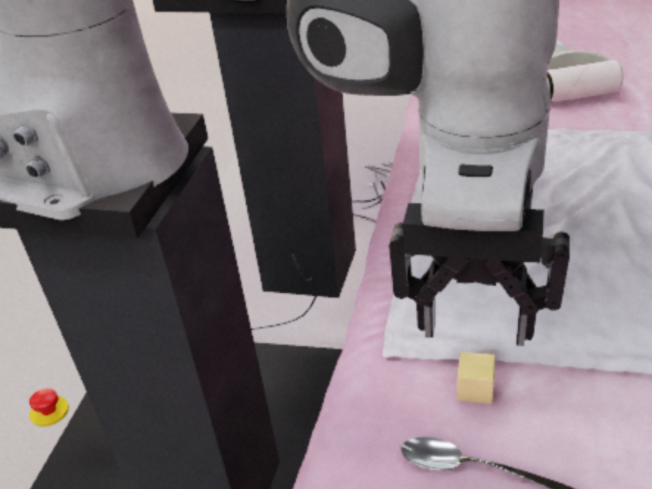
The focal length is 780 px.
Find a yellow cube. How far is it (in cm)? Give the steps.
Pixel: (468, 385)
Edge pixels: (474, 402), (477, 353)
Span in the image = sqrt((477 - 474)^2 + (402 - 353)^2) = 49 px
Physical span: about 4.3 cm
Depth = focal length * physical span / span in the image = 780 * 4.3 / 49 = 68.4 cm
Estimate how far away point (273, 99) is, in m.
1.132
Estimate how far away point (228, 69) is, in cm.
111.6
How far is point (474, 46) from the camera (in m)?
0.460
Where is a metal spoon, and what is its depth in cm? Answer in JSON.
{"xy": [433, 458], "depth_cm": 65.3}
